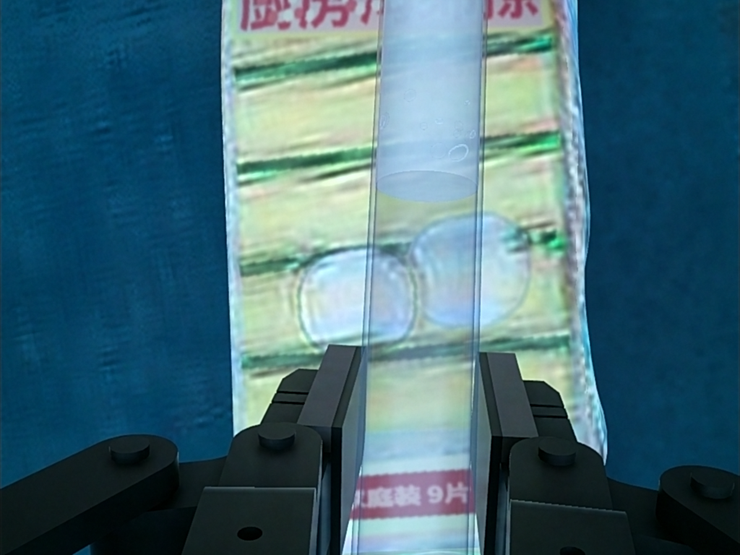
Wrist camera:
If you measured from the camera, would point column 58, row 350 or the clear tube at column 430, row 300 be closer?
the clear tube at column 430, row 300
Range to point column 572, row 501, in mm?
102 mm
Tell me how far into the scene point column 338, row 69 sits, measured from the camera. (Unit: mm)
267 mm
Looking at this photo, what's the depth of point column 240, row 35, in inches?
10.7 in
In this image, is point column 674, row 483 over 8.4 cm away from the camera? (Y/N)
Y
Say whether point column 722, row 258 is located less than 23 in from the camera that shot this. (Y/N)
Y
